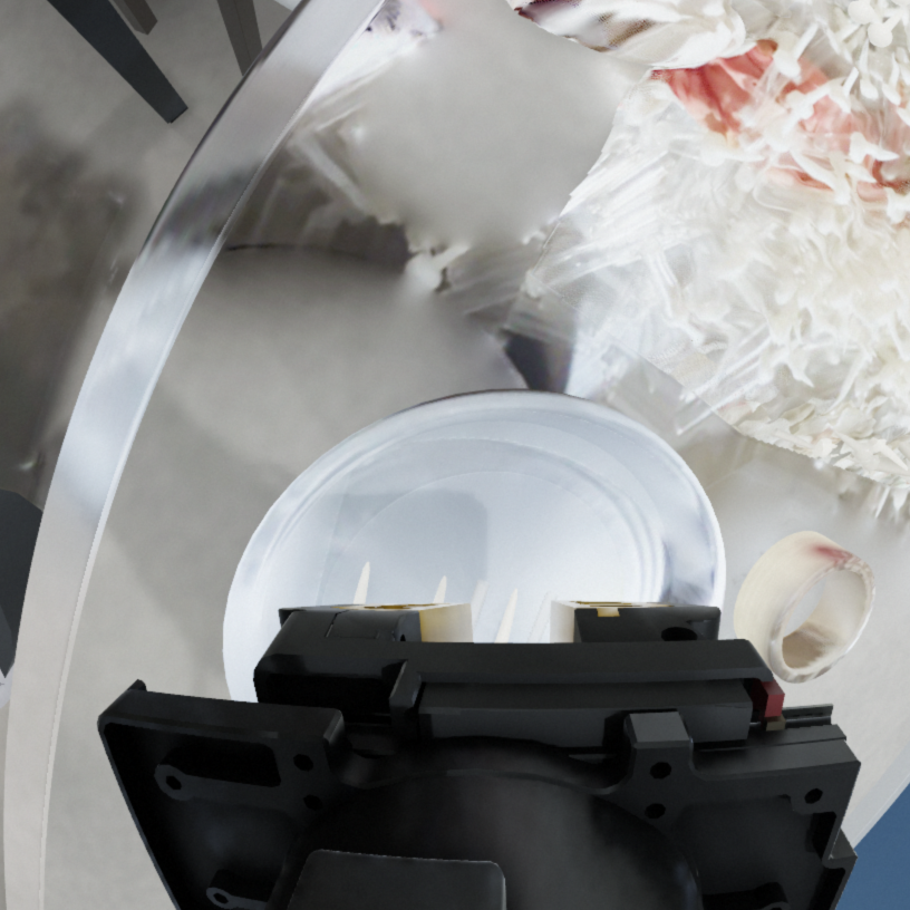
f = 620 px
the red cloth @ x=789, y=122 sideways distance from gripper	139mm to the right
offset to the white cloth @ x=679, y=13, gripper frame	70mm to the right / 237mm up / 105mm forward
the cream tape roll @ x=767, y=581 lateral offset from jaws	152mm to the right
required vertical gripper shift to the red cloth @ x=789, y=122, wrist frame	208mm up
sideways offset of pixel x=630, y=526 from fingertips	57mm to the right
